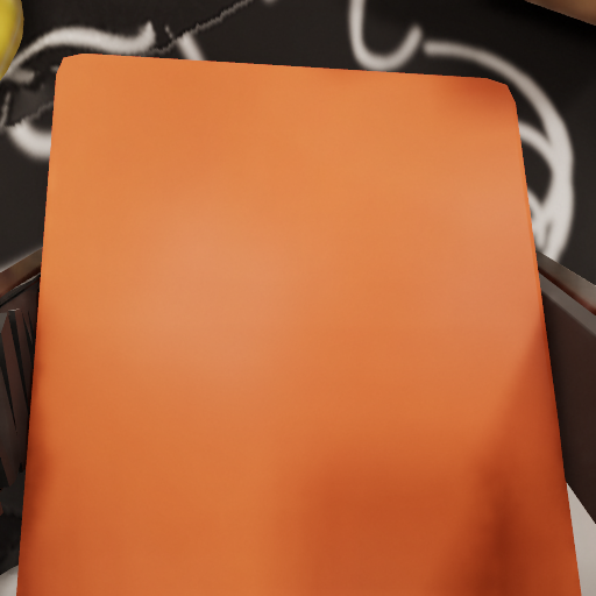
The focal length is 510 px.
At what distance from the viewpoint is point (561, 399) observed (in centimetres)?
6.3

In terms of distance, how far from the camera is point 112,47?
148mm

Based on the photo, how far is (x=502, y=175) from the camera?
0.07m

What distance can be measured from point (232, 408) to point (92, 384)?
0.058 ft

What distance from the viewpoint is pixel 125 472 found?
61 mm

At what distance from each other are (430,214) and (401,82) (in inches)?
0.80

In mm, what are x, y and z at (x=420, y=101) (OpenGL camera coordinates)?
(17, 28, -72)

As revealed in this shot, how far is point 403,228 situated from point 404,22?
0.370 ft

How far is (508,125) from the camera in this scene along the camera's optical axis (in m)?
0.07

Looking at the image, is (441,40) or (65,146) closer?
(65,146)

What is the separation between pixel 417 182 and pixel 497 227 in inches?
0.48

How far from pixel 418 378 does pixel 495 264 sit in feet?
0.06

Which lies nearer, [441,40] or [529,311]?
[529,311]

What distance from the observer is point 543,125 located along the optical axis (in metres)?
0.15

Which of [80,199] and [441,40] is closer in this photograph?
[80,199]

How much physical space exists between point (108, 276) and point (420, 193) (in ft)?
0.14

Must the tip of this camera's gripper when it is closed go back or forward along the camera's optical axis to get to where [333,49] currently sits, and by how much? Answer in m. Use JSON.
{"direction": "forward", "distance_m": 0.061}

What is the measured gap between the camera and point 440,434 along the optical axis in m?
0.06

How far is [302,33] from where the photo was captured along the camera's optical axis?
0.489 feet

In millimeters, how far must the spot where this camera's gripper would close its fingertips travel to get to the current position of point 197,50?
98

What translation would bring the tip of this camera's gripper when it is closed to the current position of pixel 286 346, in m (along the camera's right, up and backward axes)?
(0.000, -0.005, 0.023)

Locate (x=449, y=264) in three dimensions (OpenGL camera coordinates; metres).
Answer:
(0.020, 0.004, -0.067)

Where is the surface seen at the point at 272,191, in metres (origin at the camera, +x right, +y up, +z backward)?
(-0.003, 0.014, -0.069)

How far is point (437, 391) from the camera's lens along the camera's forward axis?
0.06 m

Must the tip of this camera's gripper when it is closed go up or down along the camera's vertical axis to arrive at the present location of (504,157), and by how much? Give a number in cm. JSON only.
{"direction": "up", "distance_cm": 2.0}
